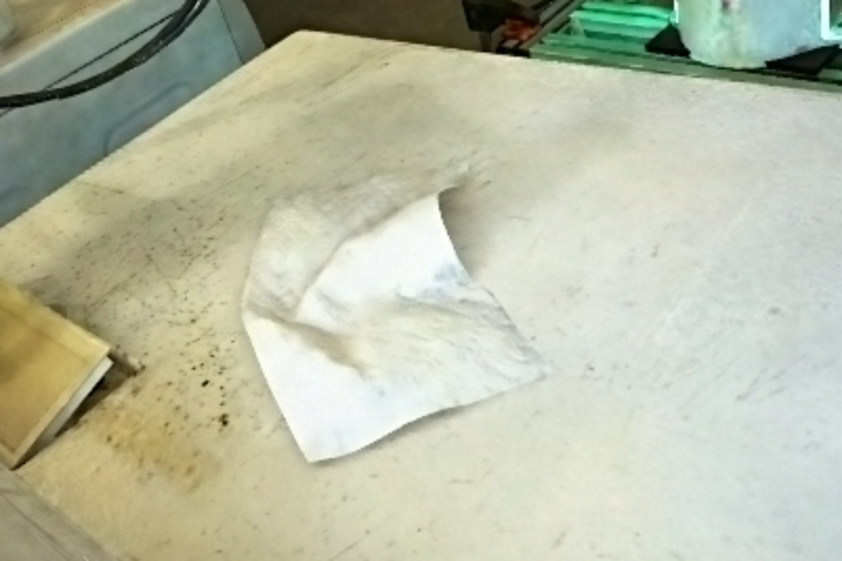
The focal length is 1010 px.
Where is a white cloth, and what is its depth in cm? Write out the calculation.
Position in the image: (379, 280)
Edge pixels: (254, 348), (461, 266)
Apparent span = √((461 − 254)² + (348 − 266)²) = 223 px
Actual span ≈ 13.2 cm
Depth = focal length × actual span / apparent span = 1010 × 13.2 / 223 = 59.8 cm
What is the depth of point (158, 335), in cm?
64.8
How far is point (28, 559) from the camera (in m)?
0.403
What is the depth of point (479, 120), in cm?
76.2
